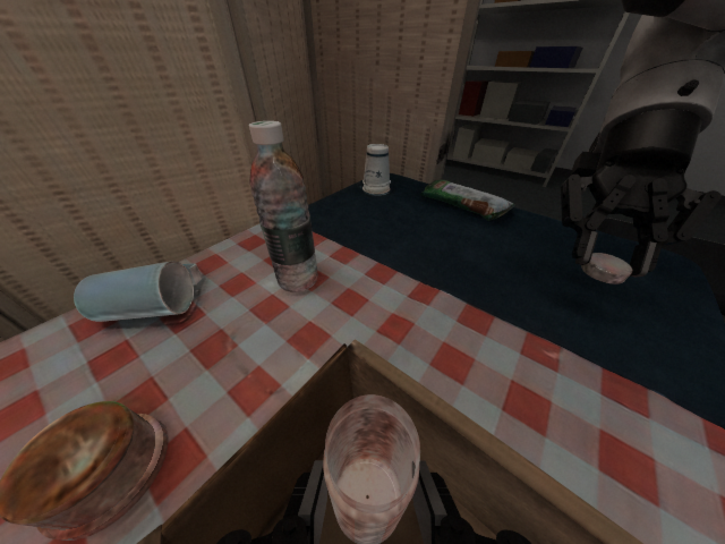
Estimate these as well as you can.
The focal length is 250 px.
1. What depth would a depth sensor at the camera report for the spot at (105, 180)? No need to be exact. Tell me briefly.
Its depth is about 17 inches.
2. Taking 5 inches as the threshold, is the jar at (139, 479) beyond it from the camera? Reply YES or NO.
YES
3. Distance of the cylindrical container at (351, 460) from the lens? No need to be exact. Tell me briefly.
Maybe 7 inches.
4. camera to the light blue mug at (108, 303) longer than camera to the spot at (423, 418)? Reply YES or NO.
YES
